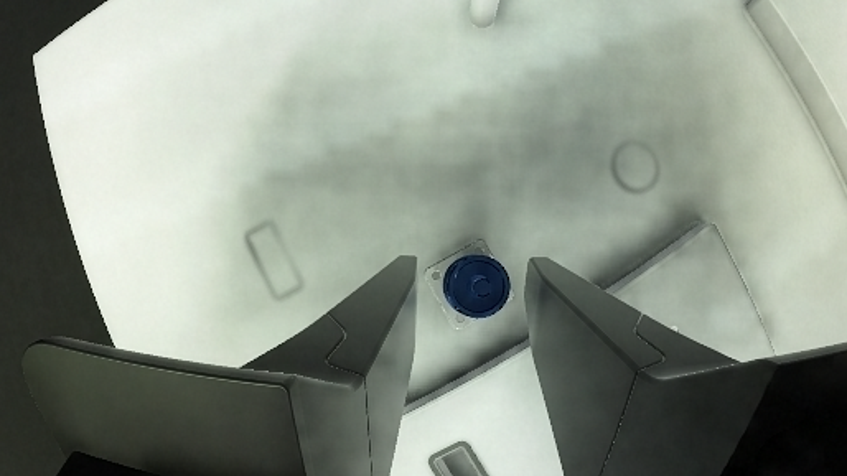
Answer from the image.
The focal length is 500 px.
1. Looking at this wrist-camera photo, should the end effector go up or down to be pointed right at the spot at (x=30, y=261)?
down
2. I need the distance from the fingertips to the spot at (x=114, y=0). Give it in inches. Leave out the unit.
5.9
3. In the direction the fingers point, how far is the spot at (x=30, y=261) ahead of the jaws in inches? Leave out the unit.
0.7
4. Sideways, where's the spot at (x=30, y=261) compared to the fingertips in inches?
left by 5.7
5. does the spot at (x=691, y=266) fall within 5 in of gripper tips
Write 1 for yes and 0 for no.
1
